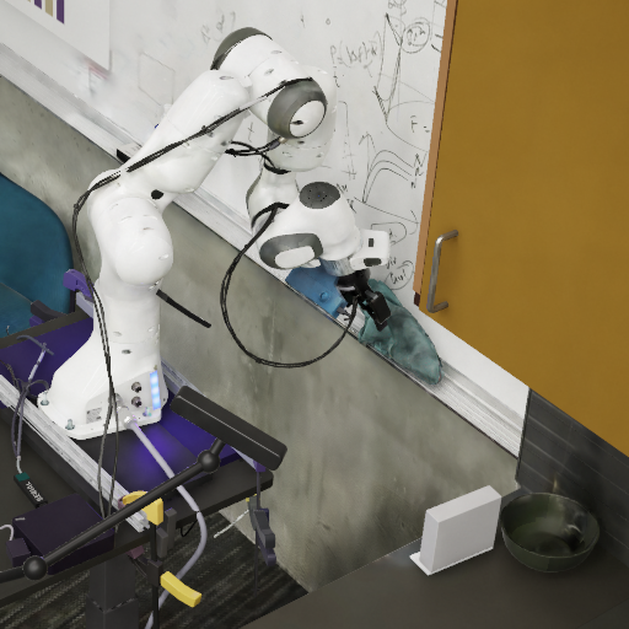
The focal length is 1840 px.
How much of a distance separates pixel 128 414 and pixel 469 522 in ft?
1.92

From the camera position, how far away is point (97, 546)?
2.83 meters

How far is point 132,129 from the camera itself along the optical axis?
4092mm

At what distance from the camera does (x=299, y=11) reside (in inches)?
137.09

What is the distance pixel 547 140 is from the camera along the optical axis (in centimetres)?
236.5

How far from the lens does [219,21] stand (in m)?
3.70

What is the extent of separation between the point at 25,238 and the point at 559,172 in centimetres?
228.3

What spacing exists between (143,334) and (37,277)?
1.37 meters

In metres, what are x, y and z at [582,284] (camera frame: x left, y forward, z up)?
(-0.350, 2.396, 0.039)

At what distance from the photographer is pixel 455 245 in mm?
2576

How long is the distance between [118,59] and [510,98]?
71.25 inches

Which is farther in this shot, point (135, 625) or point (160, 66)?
point (160, 66)

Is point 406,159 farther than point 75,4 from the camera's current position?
No

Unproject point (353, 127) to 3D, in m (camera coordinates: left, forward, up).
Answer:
(-0.073, 3.461, 0.353)

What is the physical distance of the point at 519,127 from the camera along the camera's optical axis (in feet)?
7.87

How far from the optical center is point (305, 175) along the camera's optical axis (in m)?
3.63

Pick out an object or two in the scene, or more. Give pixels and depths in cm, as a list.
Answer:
- dark green bowl (558, 522): 306.0 cm

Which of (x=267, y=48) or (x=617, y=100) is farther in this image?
(x=267, y=48)
